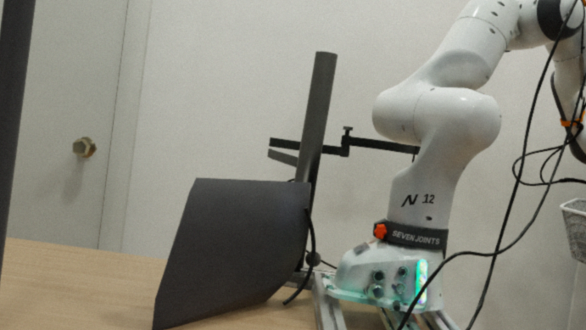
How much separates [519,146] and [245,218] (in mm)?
1153

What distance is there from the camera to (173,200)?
195.4cm

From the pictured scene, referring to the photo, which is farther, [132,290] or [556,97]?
[556,97]

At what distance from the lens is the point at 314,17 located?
1933 mm

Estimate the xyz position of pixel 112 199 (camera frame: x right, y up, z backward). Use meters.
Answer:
(-0.536, -0.103, -1.917)

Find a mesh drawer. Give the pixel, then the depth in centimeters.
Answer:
(576, 214), 166.8 centimeters

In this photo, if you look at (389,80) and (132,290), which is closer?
(132,290)

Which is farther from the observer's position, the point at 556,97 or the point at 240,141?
the point at 240,141

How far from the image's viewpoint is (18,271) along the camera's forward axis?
1.199 meters

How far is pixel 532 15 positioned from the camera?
3.966 ft

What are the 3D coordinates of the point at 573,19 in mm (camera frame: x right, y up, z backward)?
(522, 271, -1183)

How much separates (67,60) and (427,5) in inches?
42.87

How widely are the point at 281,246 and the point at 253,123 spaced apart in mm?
812

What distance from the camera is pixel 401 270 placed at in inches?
43.24

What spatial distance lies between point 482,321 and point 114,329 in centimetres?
134.2

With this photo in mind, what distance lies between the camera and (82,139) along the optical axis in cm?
186.9

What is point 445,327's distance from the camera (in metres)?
1.067

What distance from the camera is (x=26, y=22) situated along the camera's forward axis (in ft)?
2.733
